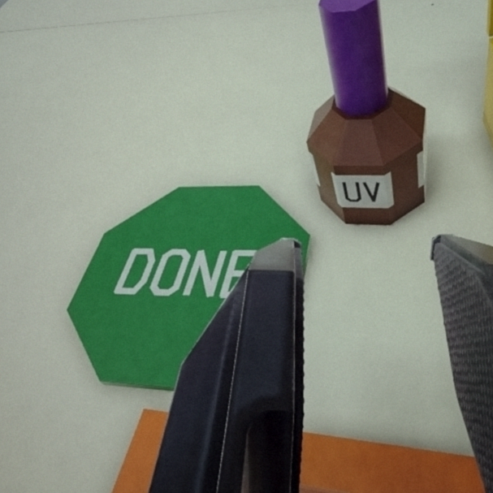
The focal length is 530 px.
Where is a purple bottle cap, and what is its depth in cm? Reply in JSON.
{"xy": [357, 9], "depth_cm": 15.9}
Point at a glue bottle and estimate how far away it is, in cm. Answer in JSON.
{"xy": [343, 157], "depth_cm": 19.2}
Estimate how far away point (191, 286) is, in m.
0.211
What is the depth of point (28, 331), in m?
0.219
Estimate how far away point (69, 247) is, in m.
0.245
